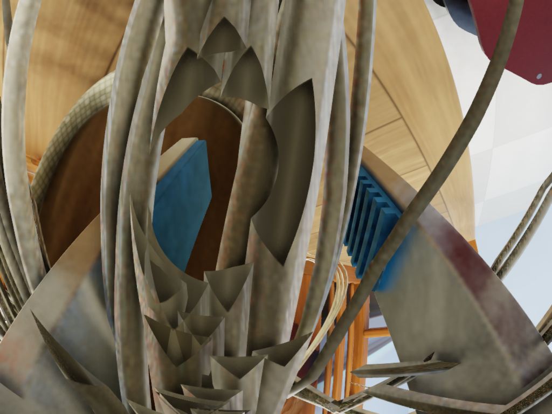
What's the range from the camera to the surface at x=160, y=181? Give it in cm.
Looks like 5 cm.
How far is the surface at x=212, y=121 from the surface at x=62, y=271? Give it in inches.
I get 6 in.
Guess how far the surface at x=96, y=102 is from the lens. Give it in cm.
I'd say 16 cm.
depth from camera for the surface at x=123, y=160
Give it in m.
The camera is 0.02 m from the surface at x=123, y=160.
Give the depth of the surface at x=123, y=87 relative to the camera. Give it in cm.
Around 2 cm.
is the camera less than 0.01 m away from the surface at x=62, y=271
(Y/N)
N.
